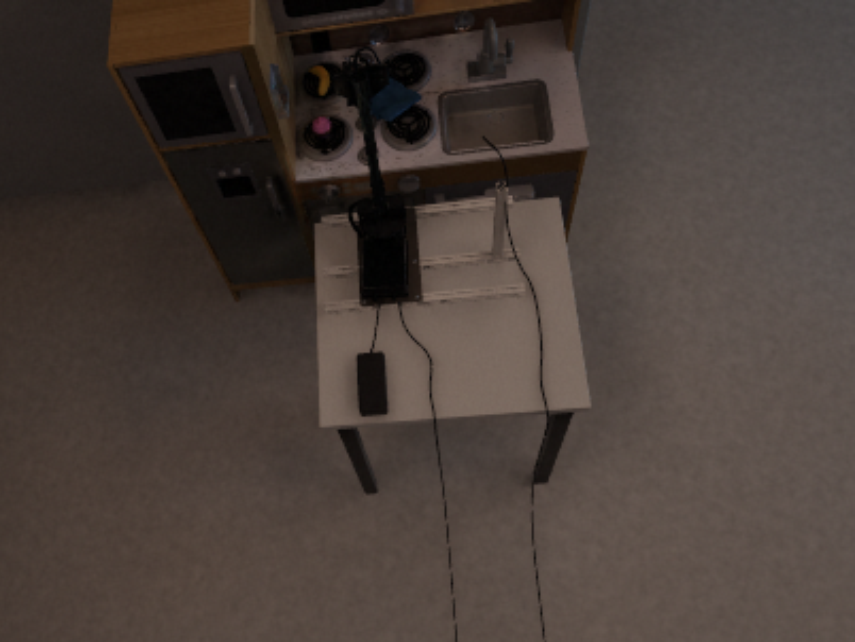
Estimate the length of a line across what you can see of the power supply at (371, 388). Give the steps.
Real size ≈ 13.5 cm
Edge pixels: (370, 352), (373, 416)
Size in pixels = sqrt((373 - 370)^2 + (416 - 352)^2) = 64 px
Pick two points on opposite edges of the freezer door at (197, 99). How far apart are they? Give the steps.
Real size ≈ 25.2 cm
Edge pixels: (139, 108), (255, 92)
Size in pixels = sqrt((255 - 139)^2 + (108 - 92)^2) = 117 px
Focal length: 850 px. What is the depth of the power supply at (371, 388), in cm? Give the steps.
Distance from the camera = focal length * real size / size in pixels = 850 * 13.5 / 64 = 179.3 cm
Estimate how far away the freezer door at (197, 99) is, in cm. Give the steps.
Distance from the camera = focal length * real size / size in pixels = 850 * 25.2 / 117 = 183.1 cm
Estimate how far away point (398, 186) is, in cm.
206.8
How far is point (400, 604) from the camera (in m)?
2.247
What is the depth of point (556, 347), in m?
1.723
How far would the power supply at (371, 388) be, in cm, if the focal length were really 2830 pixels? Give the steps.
Distance from the camera = focal length * real size / size in pixels = 2830 * 13.5 / 64 = 597.0 cm
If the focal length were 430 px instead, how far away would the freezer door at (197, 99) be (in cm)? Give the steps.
Distance from the camera = focal length * real size / size in pixels = 430 * 25.2 / 117 = 92.6 cm
